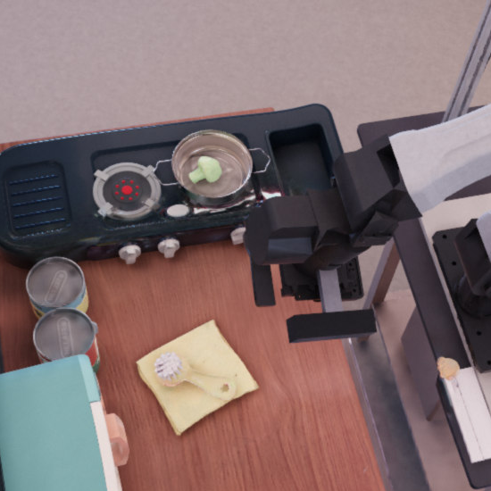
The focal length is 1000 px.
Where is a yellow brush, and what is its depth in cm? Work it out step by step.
Pixel: (170, 371)
Opposite edges: (154, 365), (237, 385)
Size in pixels = √((237 - 154)² + (385 - 365)²) = 85 px
Actual size ≈ 9.8 cm
Depth = focal length × actual size / size in pixels = 1000 × 9.8 / 85 = 115.3 cm
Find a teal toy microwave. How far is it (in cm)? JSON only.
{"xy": [55, 466], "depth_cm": 95.4}
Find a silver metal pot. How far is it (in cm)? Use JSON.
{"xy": [211, 140], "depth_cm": 125.3}
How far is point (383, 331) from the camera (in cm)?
184.3
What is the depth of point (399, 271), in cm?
211.1
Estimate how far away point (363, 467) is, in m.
1.155
